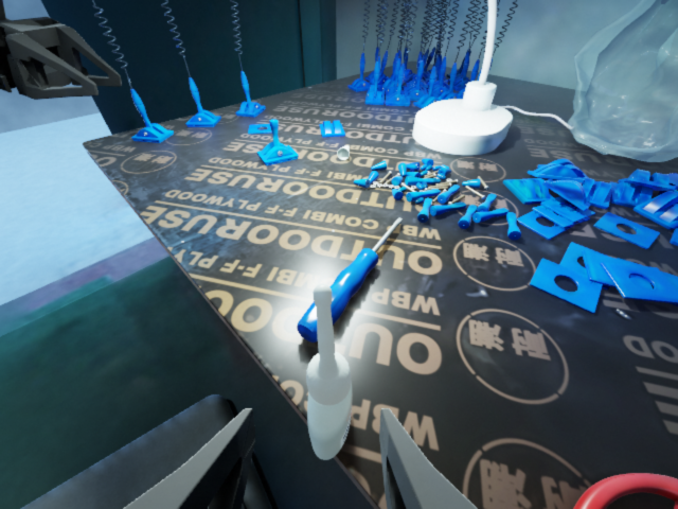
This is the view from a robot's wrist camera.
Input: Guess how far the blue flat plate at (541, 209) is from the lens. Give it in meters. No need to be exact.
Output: 0.28 m
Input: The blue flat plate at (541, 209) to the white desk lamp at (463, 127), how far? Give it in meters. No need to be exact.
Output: 0.16 m
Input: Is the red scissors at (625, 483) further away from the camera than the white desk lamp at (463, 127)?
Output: Nope
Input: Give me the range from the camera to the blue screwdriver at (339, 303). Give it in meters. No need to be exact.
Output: 0.19 m
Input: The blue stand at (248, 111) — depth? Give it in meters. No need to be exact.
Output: 0.49 m
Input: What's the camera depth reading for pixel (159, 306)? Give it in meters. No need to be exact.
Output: 1.20 m
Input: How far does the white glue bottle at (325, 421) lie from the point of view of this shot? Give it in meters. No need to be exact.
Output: 0.12 m
